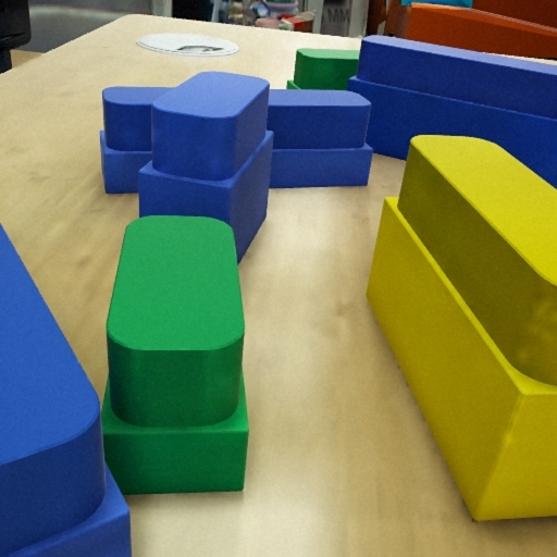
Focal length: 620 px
**Now determine: the small green block at 198,419 or the grommet cap at 174,44, which is farther from the camera?**
grommet cap

**Find the depth of the spot at pixel 7,134. Report lengths in inches.**
12.9

**Which is closer: the spot at pixel 141,493, the spot at pixel 267,95?**
spot at pixel 141,493

